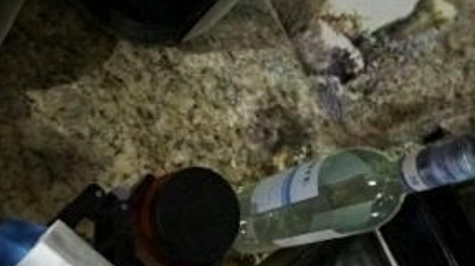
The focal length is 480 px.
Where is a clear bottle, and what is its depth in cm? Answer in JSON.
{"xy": [350, 204], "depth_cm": 39.6}
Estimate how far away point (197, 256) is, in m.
0.32
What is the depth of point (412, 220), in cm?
56.2
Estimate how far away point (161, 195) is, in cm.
32.3
